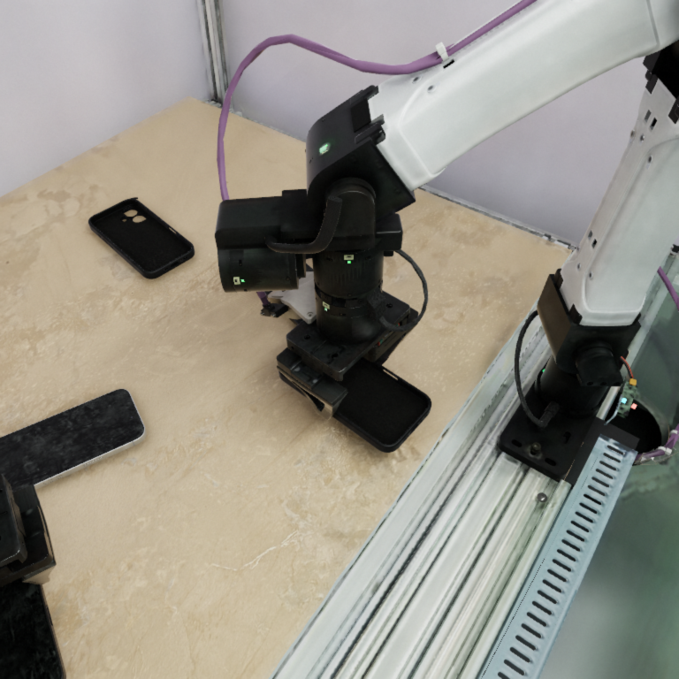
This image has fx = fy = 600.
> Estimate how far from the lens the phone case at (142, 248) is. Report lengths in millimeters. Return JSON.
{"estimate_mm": 790}
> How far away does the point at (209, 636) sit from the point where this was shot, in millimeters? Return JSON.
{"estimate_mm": 486}
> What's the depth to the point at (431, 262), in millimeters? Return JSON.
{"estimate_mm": 792}
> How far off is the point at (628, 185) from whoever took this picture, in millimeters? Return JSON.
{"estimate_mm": 435}
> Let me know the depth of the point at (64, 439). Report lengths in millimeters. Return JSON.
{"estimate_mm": 591}
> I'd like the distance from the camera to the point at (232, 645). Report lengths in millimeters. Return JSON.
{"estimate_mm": 482}
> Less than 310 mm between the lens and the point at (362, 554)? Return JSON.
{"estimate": false}
